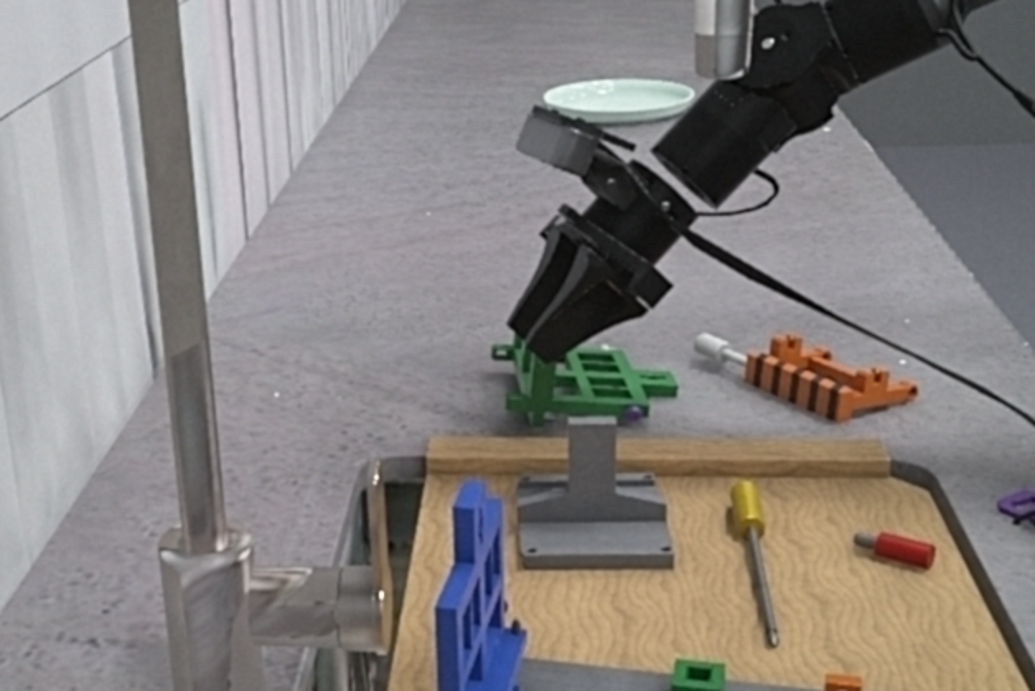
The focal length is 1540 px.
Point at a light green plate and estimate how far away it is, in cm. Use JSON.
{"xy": [572, 96], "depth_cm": 206.4}
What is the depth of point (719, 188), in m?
0.94
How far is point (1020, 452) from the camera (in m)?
0.99
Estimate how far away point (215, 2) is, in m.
1.42
